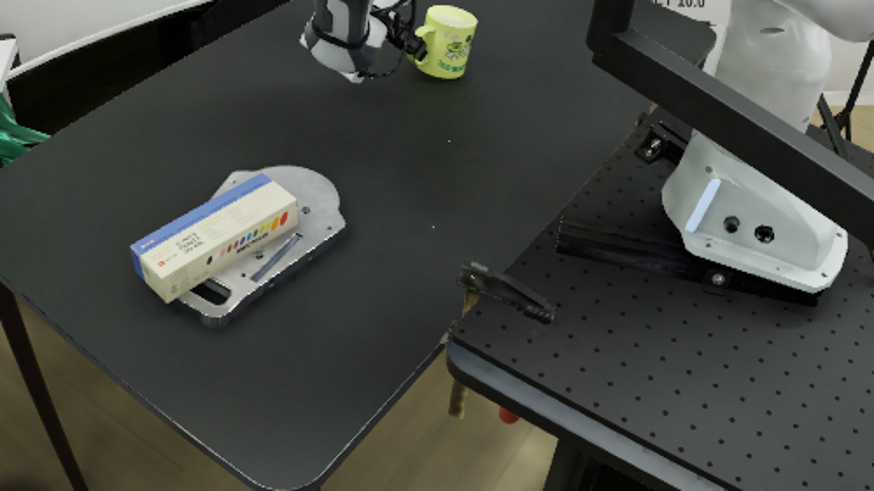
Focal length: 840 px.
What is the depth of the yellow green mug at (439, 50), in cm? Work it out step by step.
Real size ≈ 12.2 cm
Edges: (431, 75), (454, 7)
Apparent size = sqrt((454 - 431)^2 + (75 - 7)^2) = 72 px
Depth = focal length * real size / apparent size = 840 * 12.2 / 72 = 142.3 cm
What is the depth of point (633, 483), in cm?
126.5
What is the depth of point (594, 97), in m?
1.411
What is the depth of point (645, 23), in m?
1.652
